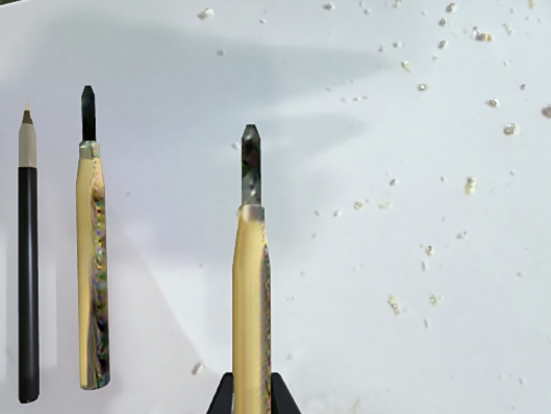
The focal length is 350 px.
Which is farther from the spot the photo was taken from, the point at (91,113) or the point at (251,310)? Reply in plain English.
The point at (91,113) is more distant.
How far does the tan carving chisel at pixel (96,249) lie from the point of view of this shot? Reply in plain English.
Depth: 0.150 m.
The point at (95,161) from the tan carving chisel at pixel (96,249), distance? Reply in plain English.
Estimated: 0.041 m.
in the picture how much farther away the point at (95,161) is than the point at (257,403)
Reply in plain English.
Looks like 0.048 m.
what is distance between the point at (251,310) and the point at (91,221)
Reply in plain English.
The distance is about 0.090 m.
